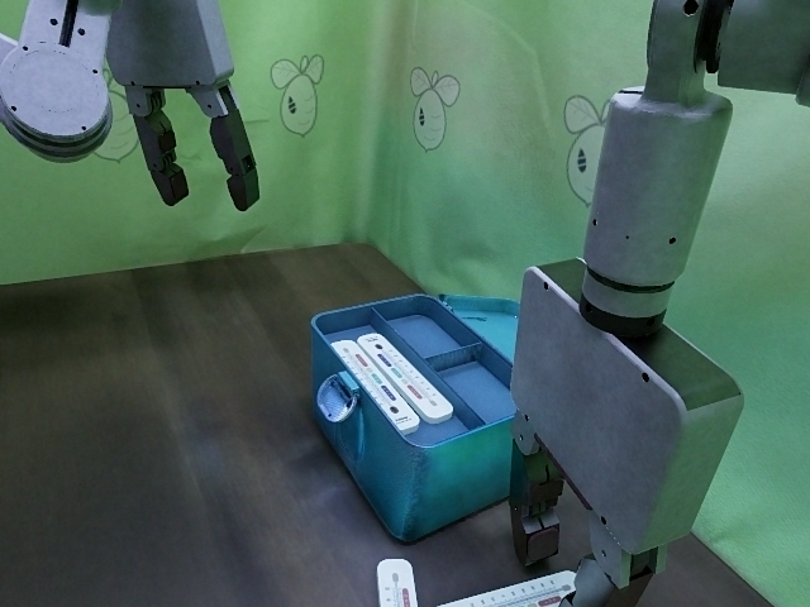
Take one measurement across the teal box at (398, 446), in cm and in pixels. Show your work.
Physical size ≈ 21.0 cm
Edge pixels: (312, 401), (498, 499)
Size in the image = √((498 - 312)² + (499 - 401)²) = 210 px
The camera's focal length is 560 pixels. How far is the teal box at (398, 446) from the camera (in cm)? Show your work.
Distance from the camera = focal length · physical size / size in the image = 560 · 21.0 / 210 = 56.0 cm
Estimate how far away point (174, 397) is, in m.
0.653
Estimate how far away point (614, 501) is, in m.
0.338
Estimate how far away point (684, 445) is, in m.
0.279
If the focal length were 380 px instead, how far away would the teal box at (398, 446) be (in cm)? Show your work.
Distance from the camera = focal length · physical size / size in the image = 380 · 21.0 / 210 = 38.0 cm
